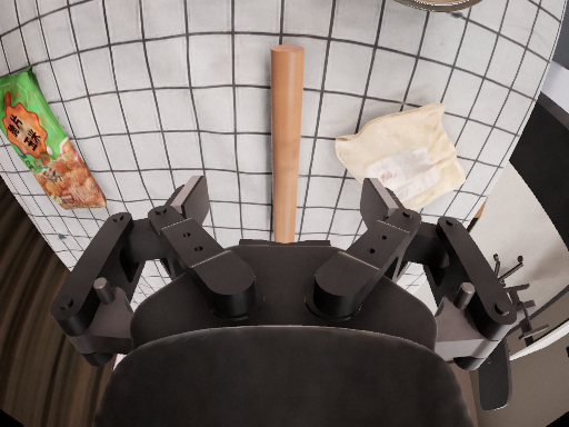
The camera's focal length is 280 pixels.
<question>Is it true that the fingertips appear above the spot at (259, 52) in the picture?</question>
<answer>No.</answer>
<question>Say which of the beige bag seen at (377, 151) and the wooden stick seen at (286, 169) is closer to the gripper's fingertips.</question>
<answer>The wooden stick.</answer>
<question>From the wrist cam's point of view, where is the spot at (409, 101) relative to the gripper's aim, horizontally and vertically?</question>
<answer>Right 11.3cm / up 4.2cm.</answer>
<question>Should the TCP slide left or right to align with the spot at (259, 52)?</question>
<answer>Left.</answer>
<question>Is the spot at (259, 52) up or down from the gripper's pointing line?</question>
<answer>Up.</answer>
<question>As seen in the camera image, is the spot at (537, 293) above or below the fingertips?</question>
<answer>Below.</answer>
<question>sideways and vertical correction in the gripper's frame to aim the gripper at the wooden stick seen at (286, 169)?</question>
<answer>Right 0.1cm / down 2.6cm.</answer>
